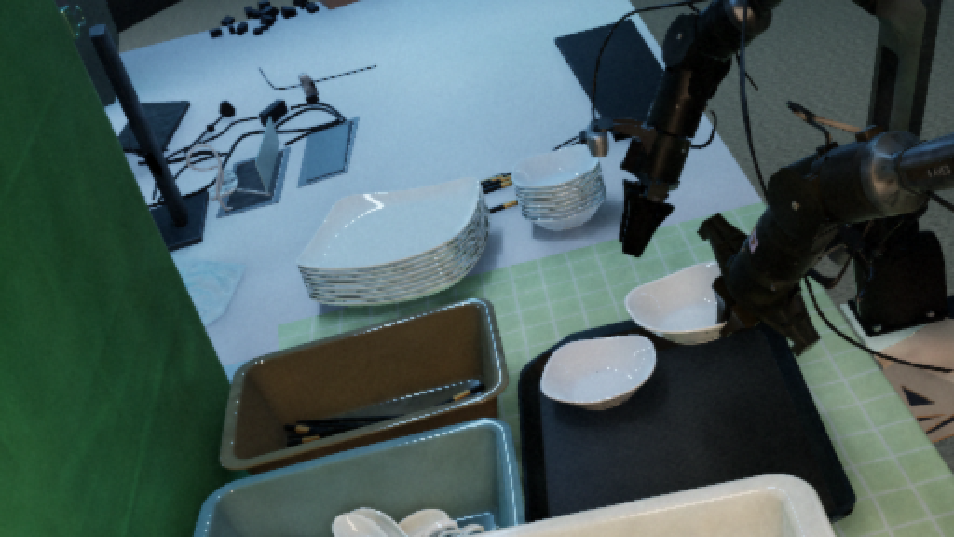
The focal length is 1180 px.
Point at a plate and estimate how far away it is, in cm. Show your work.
Position in the image: (401, 215)
Endpoints: (311, 239), (472, 214)
Size in pixels = √((472 − 311)² + (239 − 214)²) = 163 px
Actual size ≈ 23.6 cm
Distance from the camera = focal length × actual size ÷ size in pixels = 1180 × 23.6 ÷ 163 = 170.8 cm
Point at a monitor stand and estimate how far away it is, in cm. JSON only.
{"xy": [179, 232], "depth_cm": 197.5}
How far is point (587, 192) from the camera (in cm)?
163.9
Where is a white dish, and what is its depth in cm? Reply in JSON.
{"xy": [690, 295], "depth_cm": 118.8}
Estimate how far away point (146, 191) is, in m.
2.227
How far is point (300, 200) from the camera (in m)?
2.013
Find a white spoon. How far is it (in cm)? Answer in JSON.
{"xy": [349, 526], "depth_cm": 114.3}
